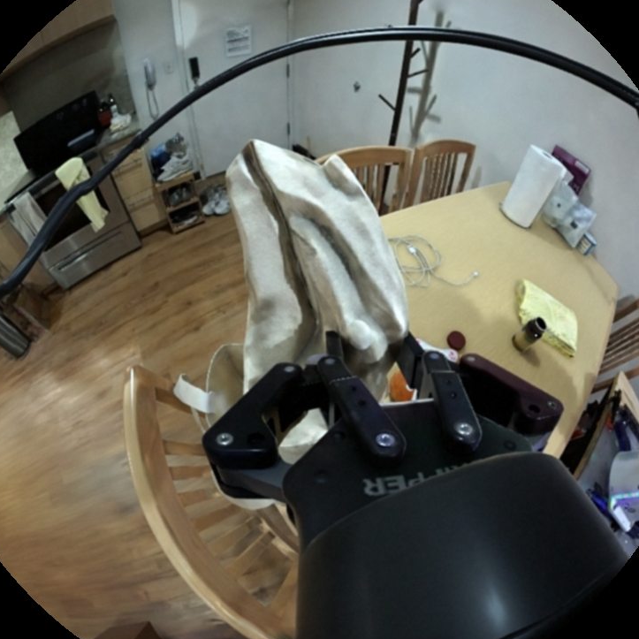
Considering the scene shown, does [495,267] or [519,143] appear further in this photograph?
[519,143]

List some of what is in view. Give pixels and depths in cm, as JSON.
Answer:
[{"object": "wooden chair", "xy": [450, 148], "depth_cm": 96.2}, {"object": "yellow folded cloth", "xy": [530, 303], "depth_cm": 54.4}, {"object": "white paper towel roll", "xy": [545, 169], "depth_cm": 56.7}]

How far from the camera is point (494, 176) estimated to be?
41.96 inches

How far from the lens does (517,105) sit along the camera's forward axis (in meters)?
0.732

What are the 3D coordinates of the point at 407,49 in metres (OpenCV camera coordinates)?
(0.436, -1.295, 0.809)

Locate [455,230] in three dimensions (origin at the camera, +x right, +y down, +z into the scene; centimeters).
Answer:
(40.3, -26.3, 71.2)

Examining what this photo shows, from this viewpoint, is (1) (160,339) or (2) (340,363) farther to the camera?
(1) (160,339)

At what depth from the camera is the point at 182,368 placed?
123.3cm

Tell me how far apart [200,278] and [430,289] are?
1.386 meters

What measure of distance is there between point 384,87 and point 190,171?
4.517 feet

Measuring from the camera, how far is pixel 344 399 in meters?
0.089

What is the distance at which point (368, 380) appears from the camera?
0.146 metres

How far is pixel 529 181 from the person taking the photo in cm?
63.8

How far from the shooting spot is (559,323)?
50.8cm

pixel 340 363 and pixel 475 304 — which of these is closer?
pixel 340 363

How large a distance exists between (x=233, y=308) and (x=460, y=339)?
3.975 ft

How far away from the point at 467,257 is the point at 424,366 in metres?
0.661

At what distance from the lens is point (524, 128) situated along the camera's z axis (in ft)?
2.553
